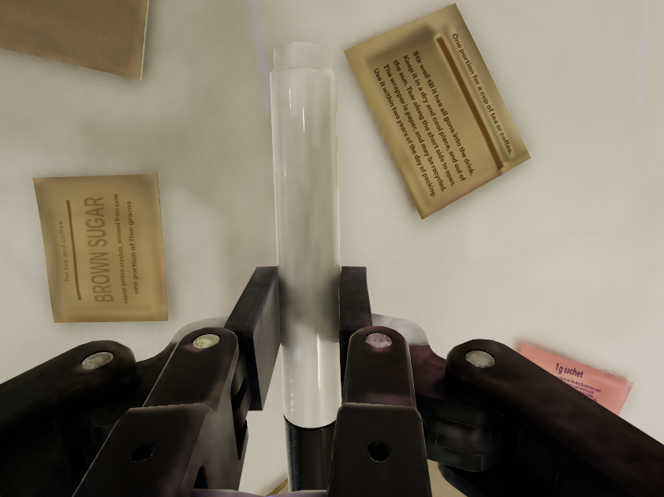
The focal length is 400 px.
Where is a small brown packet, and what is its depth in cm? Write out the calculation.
Pixel: (110, 273)
Edge pixels: (95, 175), (105, 321)
Apparent size = sqrt((105 - 95)^2 + (321 - 175)^2) = 146 px
Actual size ≈ 6.3 cm
Depth = focal length * actual size / apparent size = 400 * 6.3 / 146 = 17.3 cm
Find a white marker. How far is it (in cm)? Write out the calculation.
Pixel: (299, 292)
Edge pixels: (302, 41), (310, 427)
Apparent size = sqrt((310 - 302)^2 + (427 - 41)^2) = 386 px
Actual size ≈ 10.5 cm
Depth = focal length * actual size / apparent size = 400 * 10.5 / 386 = 10.9 cm
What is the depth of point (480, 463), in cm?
7.5
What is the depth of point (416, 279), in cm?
17.8
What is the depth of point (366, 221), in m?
0.17
